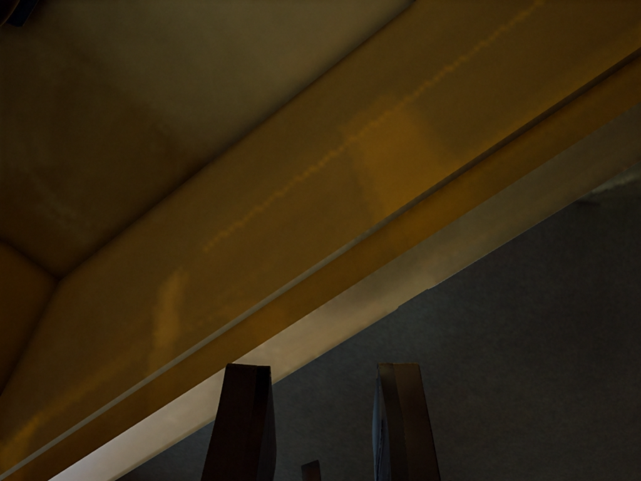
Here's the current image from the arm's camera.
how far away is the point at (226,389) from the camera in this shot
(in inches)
3 in
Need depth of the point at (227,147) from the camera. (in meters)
0.22 m
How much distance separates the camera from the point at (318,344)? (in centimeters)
12 cm
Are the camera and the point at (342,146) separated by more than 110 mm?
yes
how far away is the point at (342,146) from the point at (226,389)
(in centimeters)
9 cm
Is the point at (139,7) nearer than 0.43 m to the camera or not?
yes
